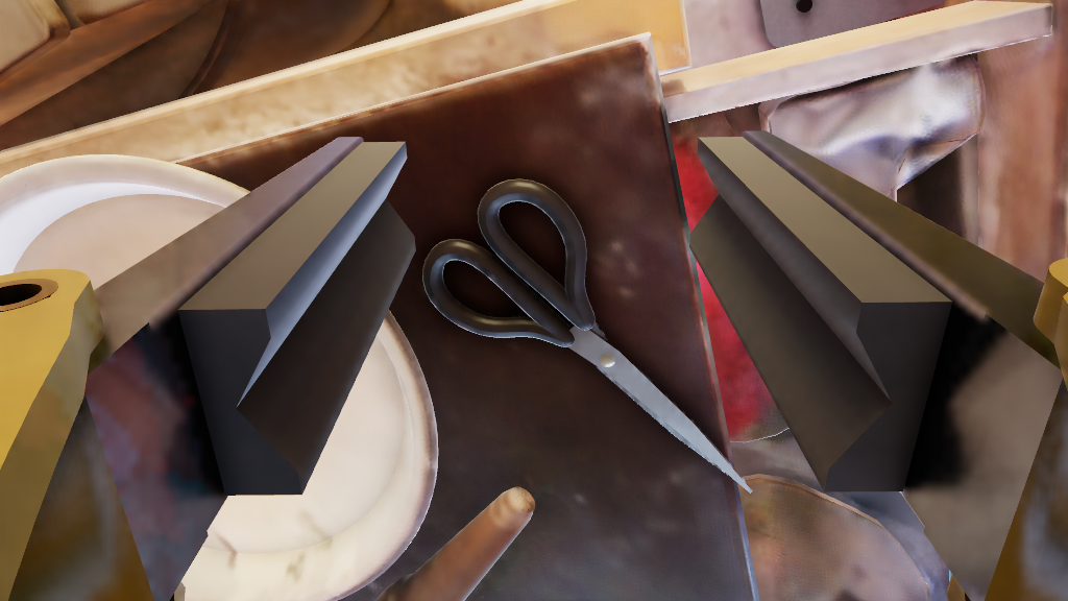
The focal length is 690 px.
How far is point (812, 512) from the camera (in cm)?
45.6
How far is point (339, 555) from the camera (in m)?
0.300
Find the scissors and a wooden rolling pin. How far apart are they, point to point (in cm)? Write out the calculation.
Scissors: at (542, 315), depth ≈ 29.6 cm
Wooden rolling pin: at (462, 570), depth ≈ 33.1 cm
Offset in the image plane ≈ 12.8 cm
Depth offset = 33.1 − 29.6 = 3.5 cm
Distance = √(offset in the image plane² + depth offset²) = √(12.8² + 3.5²) = 13.3 cm
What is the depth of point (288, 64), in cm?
67.4
